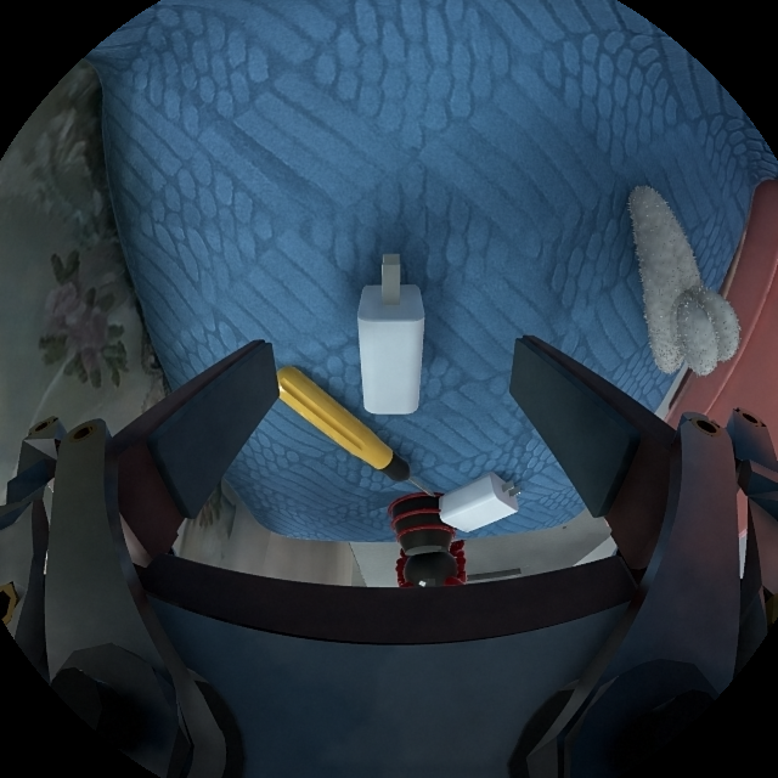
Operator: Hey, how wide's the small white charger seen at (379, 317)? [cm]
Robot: Around 2.3cm across.
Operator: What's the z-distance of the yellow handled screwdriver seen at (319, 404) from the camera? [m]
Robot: About 0.160m.
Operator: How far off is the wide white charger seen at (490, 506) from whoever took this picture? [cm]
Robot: 21.1cm, roughly.
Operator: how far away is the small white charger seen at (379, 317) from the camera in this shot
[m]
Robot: 0.104m from the camera.
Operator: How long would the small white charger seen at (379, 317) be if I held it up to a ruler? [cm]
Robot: It comes to about 6.5cm.
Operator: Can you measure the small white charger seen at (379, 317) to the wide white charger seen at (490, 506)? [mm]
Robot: Approximately 174mm.
